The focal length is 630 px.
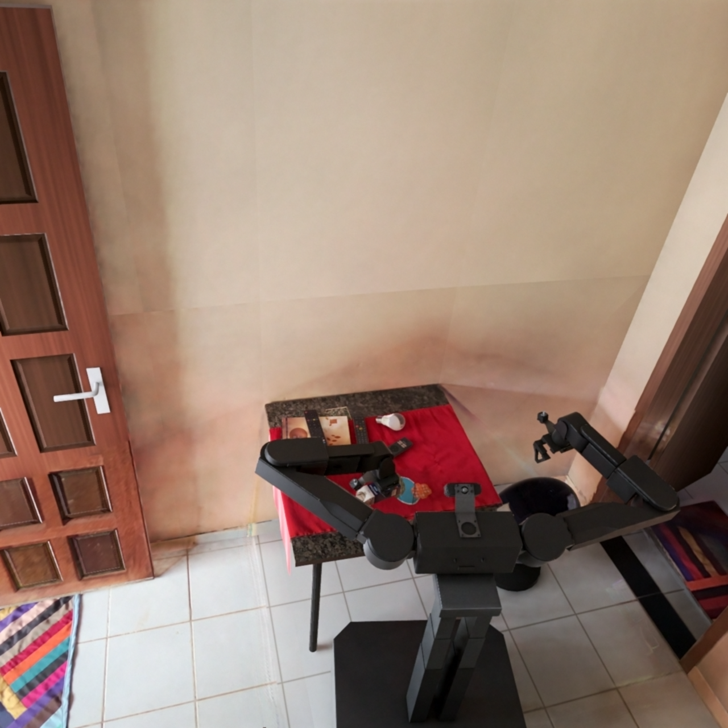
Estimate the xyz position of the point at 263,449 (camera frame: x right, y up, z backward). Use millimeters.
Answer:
(-268, -227, -1677)

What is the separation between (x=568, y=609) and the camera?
8.520 ft

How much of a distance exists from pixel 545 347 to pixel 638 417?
1.572ft

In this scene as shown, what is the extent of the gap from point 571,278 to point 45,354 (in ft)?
5.791

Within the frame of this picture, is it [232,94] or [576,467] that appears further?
[576,467]

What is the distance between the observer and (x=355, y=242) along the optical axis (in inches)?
78.23

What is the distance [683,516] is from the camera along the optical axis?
9.917 ft

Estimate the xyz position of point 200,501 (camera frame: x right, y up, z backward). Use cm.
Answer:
(-66.0, -55.7, -253.9)

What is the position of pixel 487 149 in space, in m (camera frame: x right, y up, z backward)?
(0.372, 0.648, -1.903)

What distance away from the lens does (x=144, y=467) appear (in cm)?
233.9

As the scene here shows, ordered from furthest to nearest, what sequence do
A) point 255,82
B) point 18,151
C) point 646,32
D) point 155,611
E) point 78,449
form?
point 155,611 > point 78,449 > point 646,32 > point 255,82 > point 18,151

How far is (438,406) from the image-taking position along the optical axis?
237.7 cm

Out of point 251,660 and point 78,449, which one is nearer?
point 78,449

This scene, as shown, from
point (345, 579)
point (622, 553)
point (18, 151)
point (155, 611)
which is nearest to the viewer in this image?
point (18, 151)

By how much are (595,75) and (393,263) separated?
0.805m

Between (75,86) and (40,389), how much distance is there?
0.859m

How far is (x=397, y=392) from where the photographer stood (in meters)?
2.427

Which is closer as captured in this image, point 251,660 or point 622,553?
point 251,660

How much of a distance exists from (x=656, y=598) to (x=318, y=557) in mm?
1671

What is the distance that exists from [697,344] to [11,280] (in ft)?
7.354

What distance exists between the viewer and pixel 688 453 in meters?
2.867

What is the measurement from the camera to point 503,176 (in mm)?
1971

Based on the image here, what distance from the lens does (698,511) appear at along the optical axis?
10.032ft
